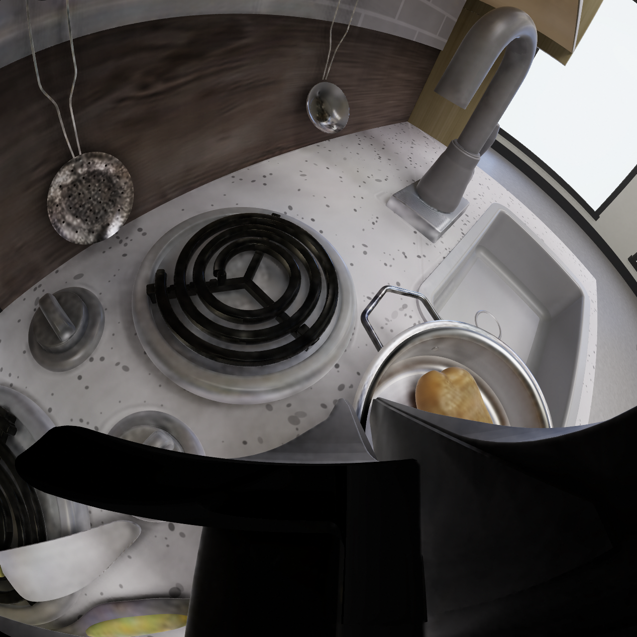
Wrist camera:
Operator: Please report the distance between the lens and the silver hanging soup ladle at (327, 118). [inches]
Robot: 9.4
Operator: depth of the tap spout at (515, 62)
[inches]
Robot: 5.2
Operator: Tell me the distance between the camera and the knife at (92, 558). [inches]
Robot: 2.9
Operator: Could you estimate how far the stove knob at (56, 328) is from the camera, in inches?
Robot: 4.7
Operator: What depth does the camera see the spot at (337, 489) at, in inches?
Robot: 3.3
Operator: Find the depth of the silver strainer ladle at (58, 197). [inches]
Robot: 4.5
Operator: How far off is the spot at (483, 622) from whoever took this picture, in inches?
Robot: 0.9
